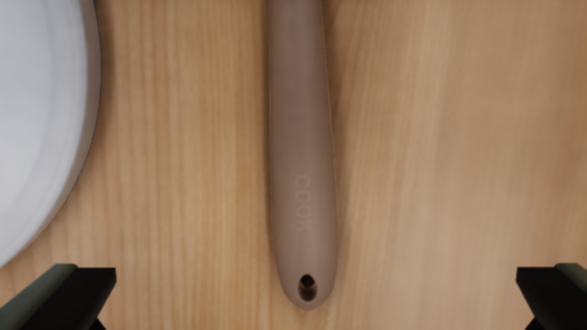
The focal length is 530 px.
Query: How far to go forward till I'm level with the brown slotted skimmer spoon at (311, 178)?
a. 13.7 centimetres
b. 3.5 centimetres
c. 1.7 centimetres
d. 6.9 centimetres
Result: d
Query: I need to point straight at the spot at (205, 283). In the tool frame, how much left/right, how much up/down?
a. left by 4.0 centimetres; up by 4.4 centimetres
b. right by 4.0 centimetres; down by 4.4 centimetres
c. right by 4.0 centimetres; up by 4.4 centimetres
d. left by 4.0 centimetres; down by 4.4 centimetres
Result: d
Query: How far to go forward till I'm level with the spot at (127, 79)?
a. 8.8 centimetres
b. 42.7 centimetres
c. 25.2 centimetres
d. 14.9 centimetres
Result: a
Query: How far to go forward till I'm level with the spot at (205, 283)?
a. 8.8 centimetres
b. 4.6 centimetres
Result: a
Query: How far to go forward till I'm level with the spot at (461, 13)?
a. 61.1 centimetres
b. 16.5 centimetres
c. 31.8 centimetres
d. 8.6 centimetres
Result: d
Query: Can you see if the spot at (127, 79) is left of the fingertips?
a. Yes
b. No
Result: a
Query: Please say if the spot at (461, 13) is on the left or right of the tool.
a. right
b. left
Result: a
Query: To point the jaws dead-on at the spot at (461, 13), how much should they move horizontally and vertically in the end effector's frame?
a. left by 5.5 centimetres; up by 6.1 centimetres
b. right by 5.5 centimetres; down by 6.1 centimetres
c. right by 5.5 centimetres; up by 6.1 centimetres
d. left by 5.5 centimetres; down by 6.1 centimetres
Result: c
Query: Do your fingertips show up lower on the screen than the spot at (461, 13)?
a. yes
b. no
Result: a
